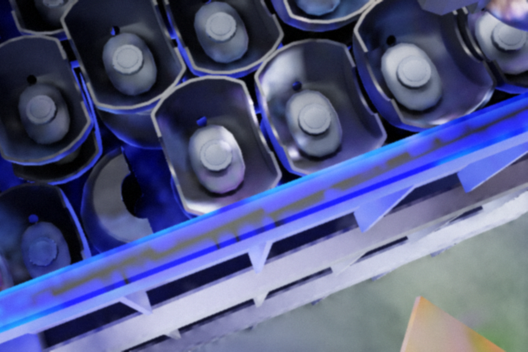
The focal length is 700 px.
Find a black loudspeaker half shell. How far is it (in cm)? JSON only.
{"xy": [243, 163], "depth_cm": 42.7}
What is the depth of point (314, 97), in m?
0.435
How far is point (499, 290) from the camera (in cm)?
84.5
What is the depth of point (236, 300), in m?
0.489
